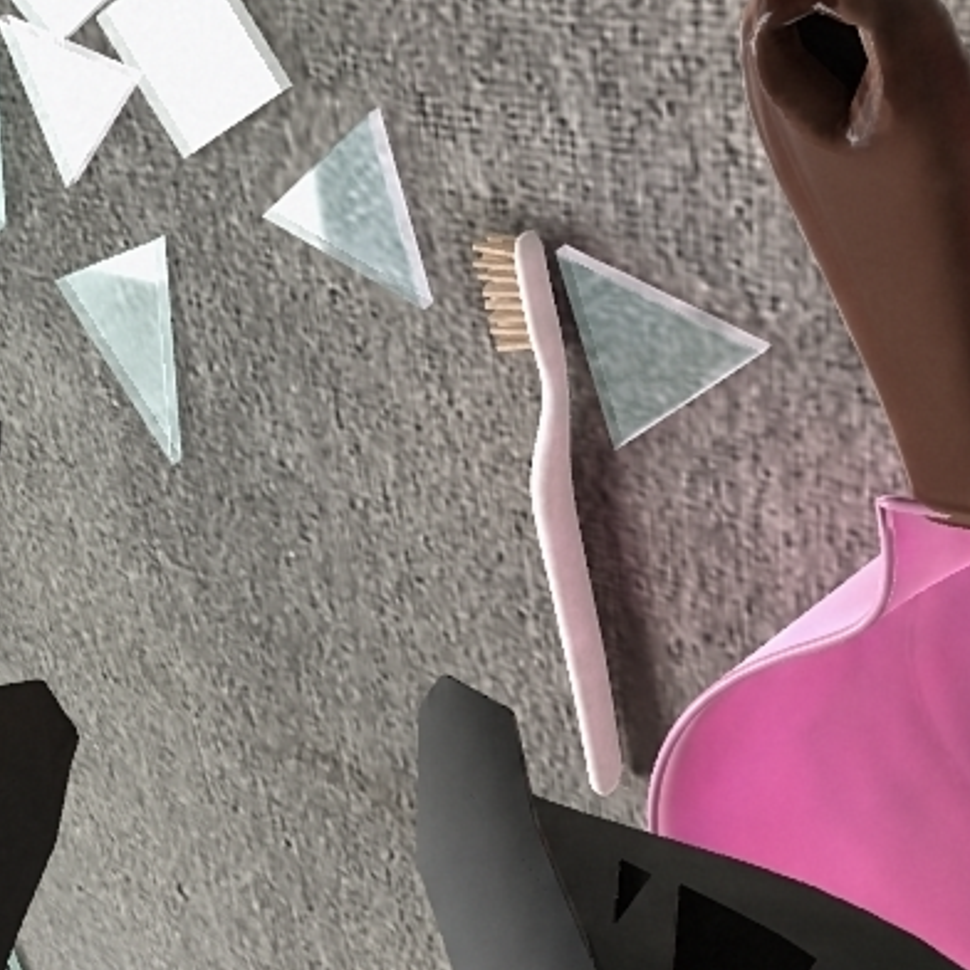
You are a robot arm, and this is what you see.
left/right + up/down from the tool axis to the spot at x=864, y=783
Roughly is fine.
Needs 16 cm to the right and 15 cm down to point at the spot at x=864, y=783.
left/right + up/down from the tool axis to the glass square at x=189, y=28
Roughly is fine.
Needs 1 cm to the left and 3 cm up to point at the glass square at x=189, y=28.
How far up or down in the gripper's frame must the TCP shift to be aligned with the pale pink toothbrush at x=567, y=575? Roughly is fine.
The up/down offset of the pale pink toothbrush at x=567, y=575 from the tool axis, in the tool frame, is 12 cm down.
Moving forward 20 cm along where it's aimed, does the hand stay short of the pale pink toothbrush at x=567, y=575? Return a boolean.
true
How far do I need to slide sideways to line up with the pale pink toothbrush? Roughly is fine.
About 10 cm to the right.
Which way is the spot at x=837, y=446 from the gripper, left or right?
That's right.
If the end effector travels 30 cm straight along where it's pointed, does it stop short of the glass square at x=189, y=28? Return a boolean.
true
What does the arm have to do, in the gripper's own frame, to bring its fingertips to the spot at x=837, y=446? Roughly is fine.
The hand-frame displacement from the fingertips to the spot at x=837, y=446 is 15 cm to the right, 7 cm down and 29 cm forward.
